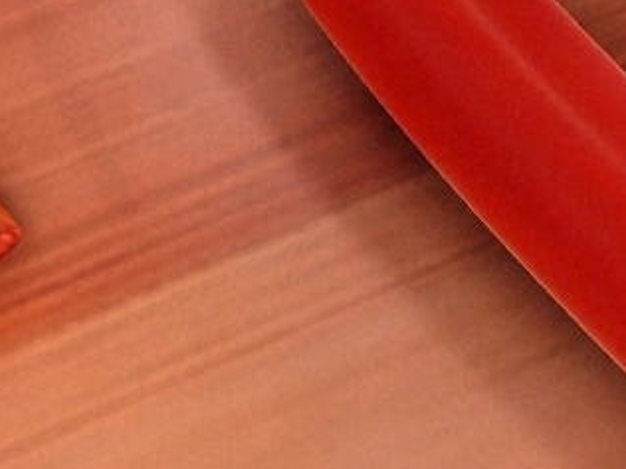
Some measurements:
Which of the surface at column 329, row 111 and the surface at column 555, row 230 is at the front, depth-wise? the surface at column 555, row 230
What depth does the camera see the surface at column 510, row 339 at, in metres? about 0.162 m
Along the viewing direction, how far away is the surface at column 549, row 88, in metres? about 0.146 m
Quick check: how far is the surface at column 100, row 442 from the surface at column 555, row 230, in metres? about 0.063 m
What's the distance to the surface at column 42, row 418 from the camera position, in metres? about 0.159 m
